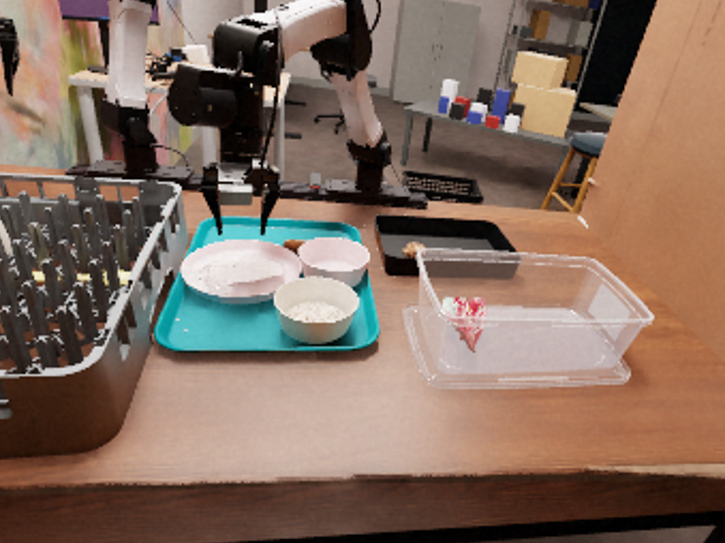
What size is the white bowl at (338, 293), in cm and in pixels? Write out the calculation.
True size ≈ 11.4 cm
Edge pixels: (276, 311), (354, 311)
Apparent size = 354 − 276 = 78 px
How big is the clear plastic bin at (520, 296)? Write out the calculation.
True size ≈ 33.1 cm
Edge pixels: (419, 311), (649, 311)
Apparent size = 649 − 419 = 230 px
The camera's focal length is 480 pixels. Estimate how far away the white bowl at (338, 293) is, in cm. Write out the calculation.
Depth = focal length × true size ÷ apparent size = 480 × 11.4 ÷ 78 = 70.2 cm
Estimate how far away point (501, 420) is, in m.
0.611
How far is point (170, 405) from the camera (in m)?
0.556
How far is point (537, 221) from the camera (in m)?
1.221
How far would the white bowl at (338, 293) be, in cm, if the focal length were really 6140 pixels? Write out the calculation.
Depth = focal length × true size ÷ apparent size = 6140 × 11.4 ÷ 78 = 897.4 cm
